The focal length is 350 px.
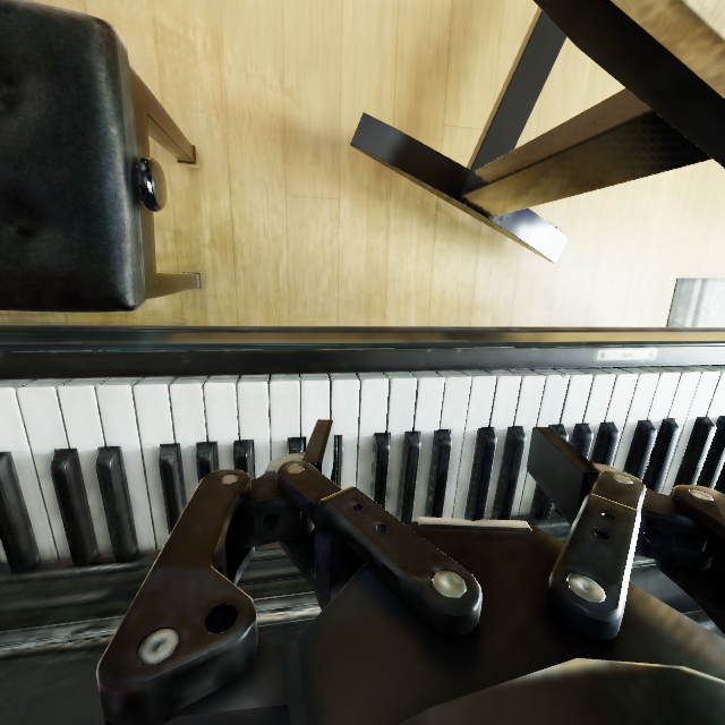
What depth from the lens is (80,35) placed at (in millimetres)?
401

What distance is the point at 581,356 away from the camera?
33.3 centimetres

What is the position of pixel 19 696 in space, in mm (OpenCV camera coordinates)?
(-199, 194, 205)

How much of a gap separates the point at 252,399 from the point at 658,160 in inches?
22.44

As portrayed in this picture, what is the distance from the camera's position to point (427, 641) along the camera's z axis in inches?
2.40

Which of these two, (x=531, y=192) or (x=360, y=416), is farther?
(x=531, y=192)

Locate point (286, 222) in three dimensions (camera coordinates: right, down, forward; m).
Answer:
(-0.202, -0.370, 0.935)

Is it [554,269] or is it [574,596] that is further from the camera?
[554,269]

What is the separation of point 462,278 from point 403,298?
190 millimetres

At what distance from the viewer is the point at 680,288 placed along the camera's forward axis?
1.196 meters

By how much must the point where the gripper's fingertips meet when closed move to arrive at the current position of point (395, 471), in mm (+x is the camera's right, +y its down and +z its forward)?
(0, 63, 143)

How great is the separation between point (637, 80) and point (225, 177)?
83.6 cm

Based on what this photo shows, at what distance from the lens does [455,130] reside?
954 millimetres

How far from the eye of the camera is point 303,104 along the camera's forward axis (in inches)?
34.50

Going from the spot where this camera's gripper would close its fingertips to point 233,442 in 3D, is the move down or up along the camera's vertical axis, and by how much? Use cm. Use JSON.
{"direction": "down", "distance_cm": 2.9}

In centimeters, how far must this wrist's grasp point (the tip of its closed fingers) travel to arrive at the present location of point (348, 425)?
13.0

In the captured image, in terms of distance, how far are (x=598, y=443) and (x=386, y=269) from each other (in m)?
0.772

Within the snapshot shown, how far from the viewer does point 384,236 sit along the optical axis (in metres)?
0.988

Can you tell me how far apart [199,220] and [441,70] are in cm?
73.1

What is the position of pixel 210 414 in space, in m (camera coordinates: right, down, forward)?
(-0.115, 0.039, 0.266)

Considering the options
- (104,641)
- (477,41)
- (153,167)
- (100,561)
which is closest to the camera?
(104,641)

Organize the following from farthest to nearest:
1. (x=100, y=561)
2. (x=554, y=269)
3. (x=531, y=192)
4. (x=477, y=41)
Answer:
(x=554, y=269) → (x=477, y=41) → (x=531, y=192) → (x=100, y=561)

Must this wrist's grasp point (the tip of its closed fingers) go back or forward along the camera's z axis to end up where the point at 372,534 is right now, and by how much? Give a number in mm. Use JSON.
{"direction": "back", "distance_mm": 90}

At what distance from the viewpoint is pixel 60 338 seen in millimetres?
276

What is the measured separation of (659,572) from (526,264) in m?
0.956

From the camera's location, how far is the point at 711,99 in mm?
332
